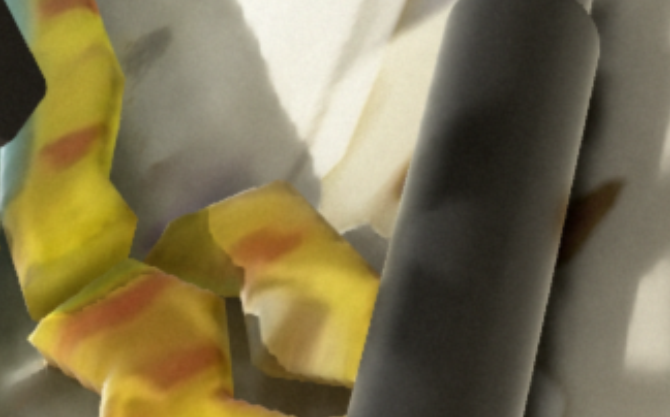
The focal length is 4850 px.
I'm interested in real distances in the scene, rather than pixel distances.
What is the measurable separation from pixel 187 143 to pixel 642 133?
0.111 metres

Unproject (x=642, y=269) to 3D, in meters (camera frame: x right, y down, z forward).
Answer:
(0.035, 0.007, 0.548)

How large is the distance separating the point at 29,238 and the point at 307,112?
0.051 meters

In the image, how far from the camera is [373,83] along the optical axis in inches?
25.07

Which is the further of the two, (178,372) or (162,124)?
(162,124)

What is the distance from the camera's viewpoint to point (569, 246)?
0.565 metres

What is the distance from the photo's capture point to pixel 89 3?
660mm

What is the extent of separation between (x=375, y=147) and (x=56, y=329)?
0.158 feet

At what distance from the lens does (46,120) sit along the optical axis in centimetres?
63.5

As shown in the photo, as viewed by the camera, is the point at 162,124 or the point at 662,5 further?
the point at 162,124

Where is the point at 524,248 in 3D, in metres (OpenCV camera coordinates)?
(0.021, 0.005, 0.549)

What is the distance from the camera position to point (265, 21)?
67.7 centimetres

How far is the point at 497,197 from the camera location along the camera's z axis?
1.812 ft

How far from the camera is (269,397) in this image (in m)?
0.593

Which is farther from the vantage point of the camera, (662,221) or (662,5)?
(662,5)

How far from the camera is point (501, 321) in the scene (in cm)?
53.8

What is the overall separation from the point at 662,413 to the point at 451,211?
0.136ft
